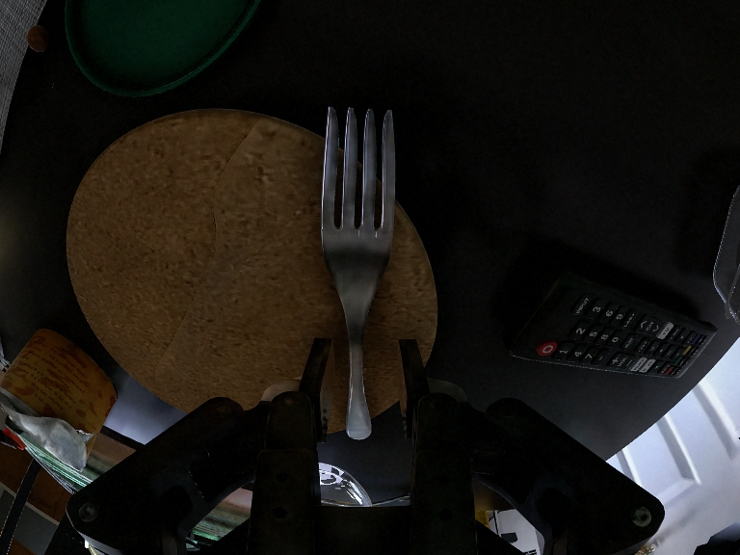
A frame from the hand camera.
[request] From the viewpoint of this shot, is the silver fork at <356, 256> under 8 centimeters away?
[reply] no
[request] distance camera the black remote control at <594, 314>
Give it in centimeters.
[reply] 11.5 centimeters
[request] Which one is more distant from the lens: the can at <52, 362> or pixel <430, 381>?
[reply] the can at <52, 362>
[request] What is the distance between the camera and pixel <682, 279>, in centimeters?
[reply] 13.3 centimeters
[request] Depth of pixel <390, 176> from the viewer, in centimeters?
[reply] 9.0 centimeters
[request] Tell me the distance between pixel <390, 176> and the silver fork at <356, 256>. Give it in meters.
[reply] 0.032 meters
